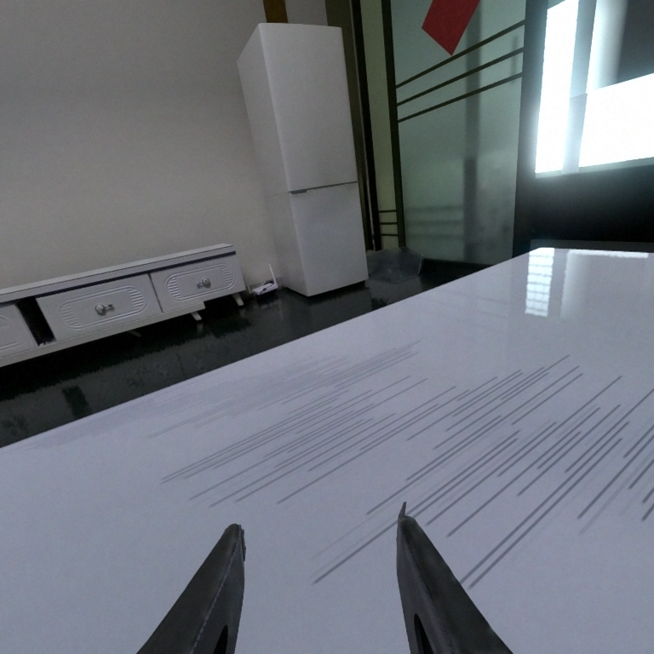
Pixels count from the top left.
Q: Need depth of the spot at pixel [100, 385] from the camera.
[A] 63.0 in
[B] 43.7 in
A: A
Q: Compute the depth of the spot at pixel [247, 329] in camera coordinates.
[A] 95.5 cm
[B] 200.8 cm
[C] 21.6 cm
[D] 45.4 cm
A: B
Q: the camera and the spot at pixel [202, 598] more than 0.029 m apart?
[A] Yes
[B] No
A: A
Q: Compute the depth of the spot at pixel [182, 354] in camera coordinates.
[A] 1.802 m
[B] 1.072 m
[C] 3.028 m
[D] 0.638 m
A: A
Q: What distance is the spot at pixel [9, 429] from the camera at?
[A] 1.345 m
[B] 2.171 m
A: A
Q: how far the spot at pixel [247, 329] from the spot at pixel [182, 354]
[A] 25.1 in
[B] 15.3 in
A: B
